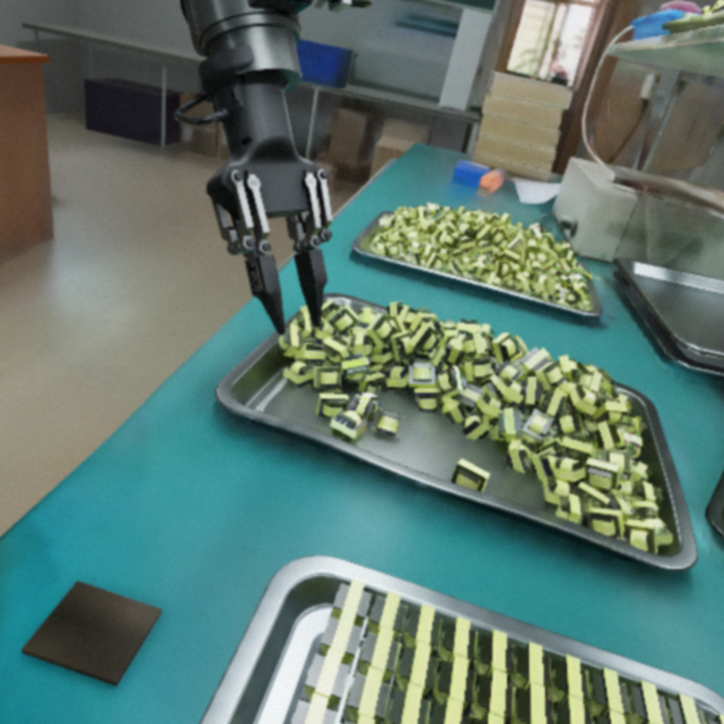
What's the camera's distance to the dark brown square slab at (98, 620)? 30.7 centimetres.
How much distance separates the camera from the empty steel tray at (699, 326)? 85.6 centimetres.
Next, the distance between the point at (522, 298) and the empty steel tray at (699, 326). 26.3 centimetres.
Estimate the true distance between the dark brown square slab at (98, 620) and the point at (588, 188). 111.4 centimetres.
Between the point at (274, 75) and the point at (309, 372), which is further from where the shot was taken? The point at (309, 372).
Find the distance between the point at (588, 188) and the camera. 113.8 centimetres.
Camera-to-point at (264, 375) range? 53.4 centimetres.
